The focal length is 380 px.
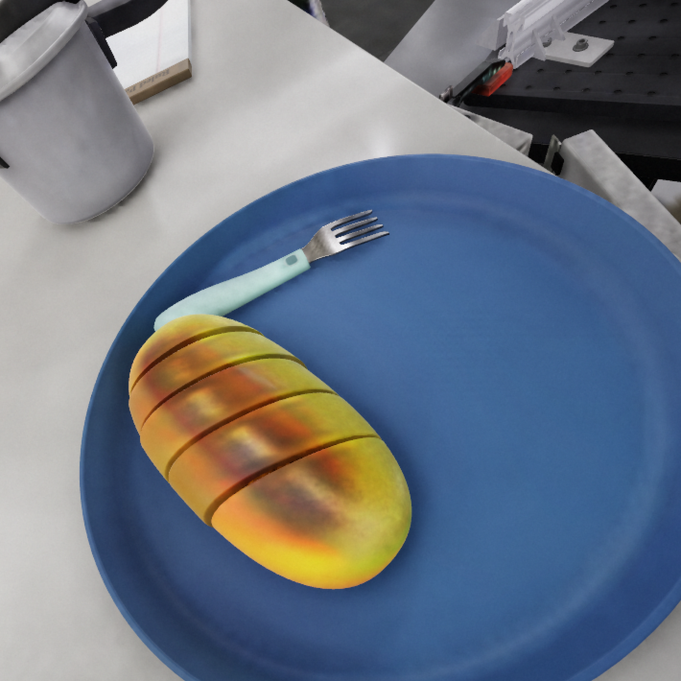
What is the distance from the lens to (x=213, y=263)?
228 mm

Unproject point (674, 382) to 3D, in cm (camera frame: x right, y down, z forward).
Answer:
(11.1, 1.9, 14.4)

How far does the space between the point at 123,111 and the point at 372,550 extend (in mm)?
340

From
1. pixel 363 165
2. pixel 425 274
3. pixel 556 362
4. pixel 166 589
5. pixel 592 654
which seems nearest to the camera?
pixel 592 654

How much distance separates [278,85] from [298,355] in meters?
0.260

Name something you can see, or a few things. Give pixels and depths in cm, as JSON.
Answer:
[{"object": "fork", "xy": [267, 278], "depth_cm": 21.1}, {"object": "light grey pot", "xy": [92, 136], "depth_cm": 27.6}, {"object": "pot lid", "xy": [22, 2], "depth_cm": 25.6}]

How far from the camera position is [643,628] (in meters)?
0.092

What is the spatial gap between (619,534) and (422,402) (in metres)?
0.076

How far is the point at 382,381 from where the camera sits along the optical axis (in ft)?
0.556

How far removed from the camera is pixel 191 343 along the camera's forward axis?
158 millimetres

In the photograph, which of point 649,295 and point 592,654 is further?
point 649,295

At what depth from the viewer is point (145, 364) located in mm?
159

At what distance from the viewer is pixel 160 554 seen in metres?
0.137

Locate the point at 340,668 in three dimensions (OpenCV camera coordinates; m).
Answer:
(-0.001, 0.112, 0.106)

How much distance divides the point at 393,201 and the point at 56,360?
228 mm

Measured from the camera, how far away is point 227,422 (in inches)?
5.16

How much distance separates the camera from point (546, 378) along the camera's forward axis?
15.8 centimetres

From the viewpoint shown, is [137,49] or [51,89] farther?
[137,49]
